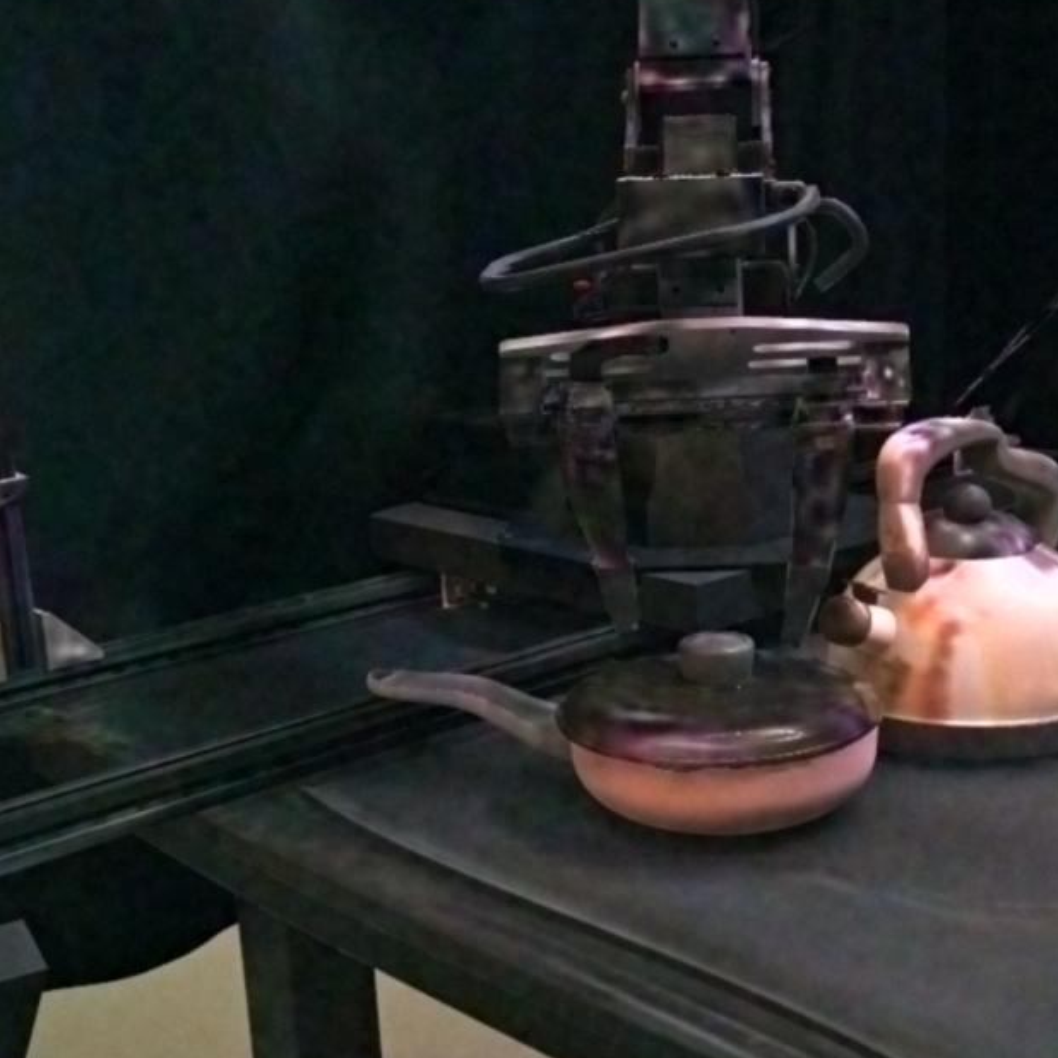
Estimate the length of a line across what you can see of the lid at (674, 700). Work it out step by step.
True span ~ 11.6 cm
Opposite edges: (561, 700), (881, 700)
Span in the image = 881 - 561 = 320 px
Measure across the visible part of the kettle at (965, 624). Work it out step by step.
True span ~ 13.5 cm
Opposite edges: (915, 423), (1000, 761)
Span in the image = sqrt((1000 - 915)**2 + (761 - 423)**2) = 349 px
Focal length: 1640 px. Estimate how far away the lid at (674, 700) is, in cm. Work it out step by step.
Depth = focal length * true span / span in the image = 1640 * 11.6 / 320 = 59.5 cm
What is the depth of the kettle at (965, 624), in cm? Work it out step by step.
Depth = focal length * true span / span in the image = 1640 * 13.5 / 349 = 63.4 cm
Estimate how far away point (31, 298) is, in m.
0.747
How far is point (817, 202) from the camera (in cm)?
54.1
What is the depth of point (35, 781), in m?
0.799
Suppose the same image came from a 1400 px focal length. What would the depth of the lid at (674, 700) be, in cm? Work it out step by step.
Depth = focal length * true span / span in the image = 1400 * 11.6 / 320 = 50.8 cm
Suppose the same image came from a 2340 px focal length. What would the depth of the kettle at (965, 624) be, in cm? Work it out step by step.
Depth = focal length * true span / span in the image = 2340 * 13.5 / 349 = 90.5 cm
